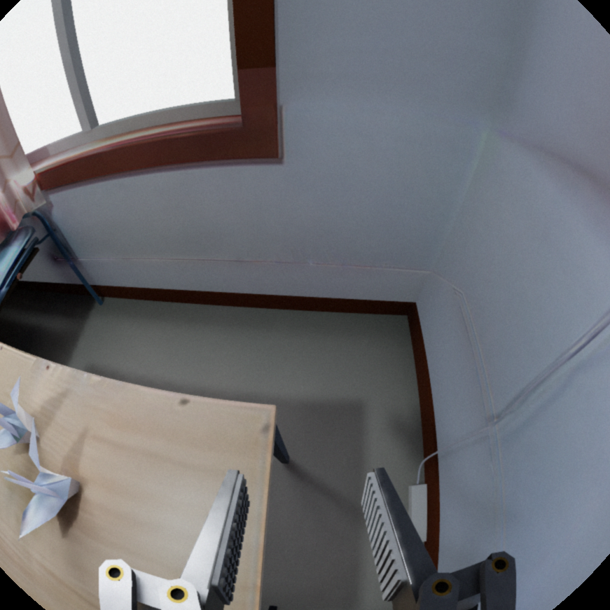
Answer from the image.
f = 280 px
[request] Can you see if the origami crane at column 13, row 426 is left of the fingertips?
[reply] Yep
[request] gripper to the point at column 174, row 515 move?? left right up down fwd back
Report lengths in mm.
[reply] 132 millimetres left, 158 millimetres down and 81 millimetres forward
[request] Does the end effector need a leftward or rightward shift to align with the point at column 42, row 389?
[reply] Left
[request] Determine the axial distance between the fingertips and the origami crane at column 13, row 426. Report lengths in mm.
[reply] Around 81 millimetres
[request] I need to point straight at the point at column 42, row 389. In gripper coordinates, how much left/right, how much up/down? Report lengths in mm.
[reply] 386 millimetres left and 82 millimetres down
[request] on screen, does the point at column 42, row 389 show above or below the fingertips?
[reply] Above
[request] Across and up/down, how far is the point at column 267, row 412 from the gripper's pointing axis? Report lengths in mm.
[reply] 37 millimetres left and 71 millimetres down
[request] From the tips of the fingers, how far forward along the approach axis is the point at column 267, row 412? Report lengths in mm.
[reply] Around 173 millimetres
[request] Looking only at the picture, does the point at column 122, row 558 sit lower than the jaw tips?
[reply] Yep
